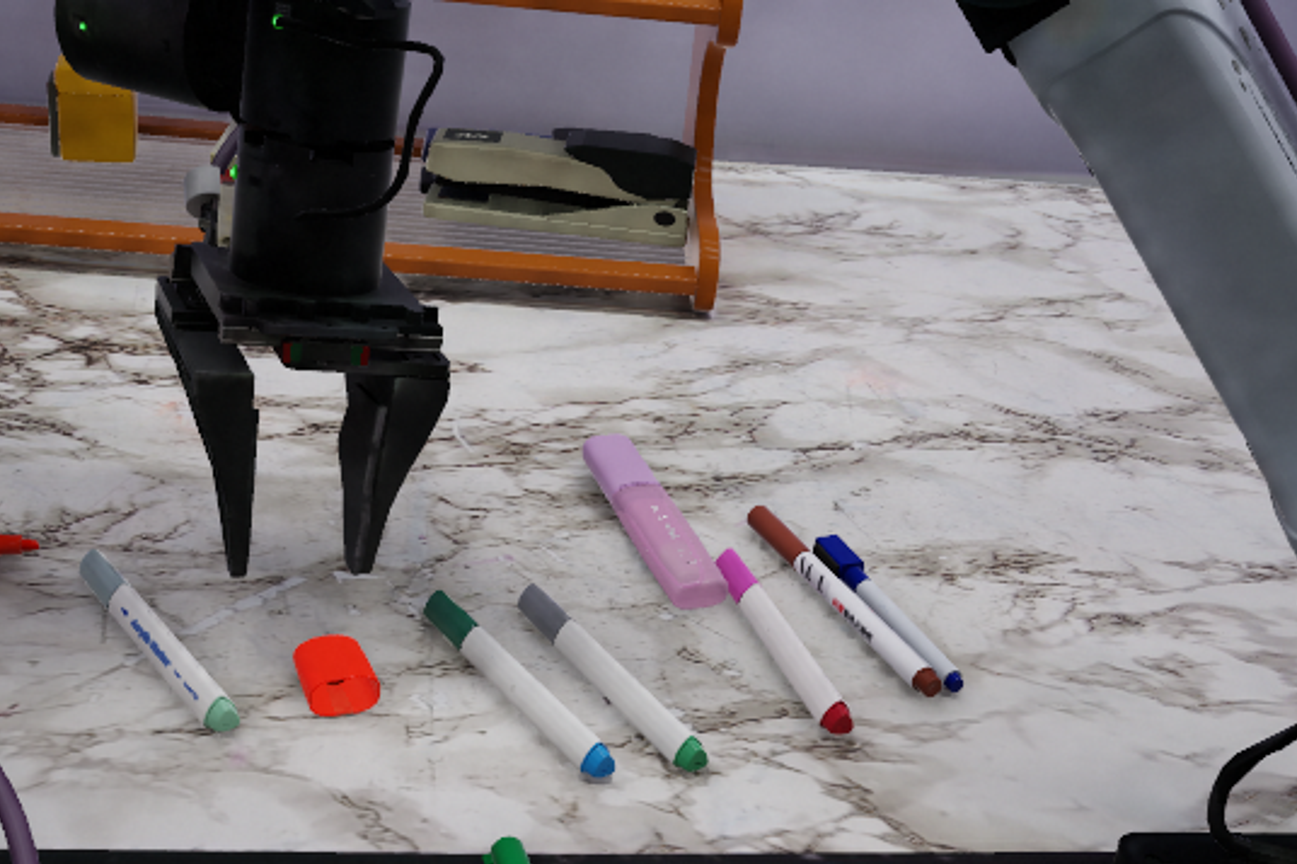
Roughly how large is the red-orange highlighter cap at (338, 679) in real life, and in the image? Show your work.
Physical size: about 3.2 cm
Edge pixels: (324, 636), (350, 713)
Apparent size = sqrt((350 - 324)^2 + (713 - 636)^2) = 81 px
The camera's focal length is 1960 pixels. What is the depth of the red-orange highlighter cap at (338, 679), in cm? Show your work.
Distance = focal length * physical size / apparent size = 1960 * 3.2 / 81 = 77.4 cm
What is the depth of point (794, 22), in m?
1.298
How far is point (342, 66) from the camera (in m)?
0.684
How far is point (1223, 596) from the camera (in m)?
0.870
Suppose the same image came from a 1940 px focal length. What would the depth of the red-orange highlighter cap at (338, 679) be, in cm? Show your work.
Distance = focal length * physical size / apparent size = 1940 * 3.2 / 81 = 76.6 cm
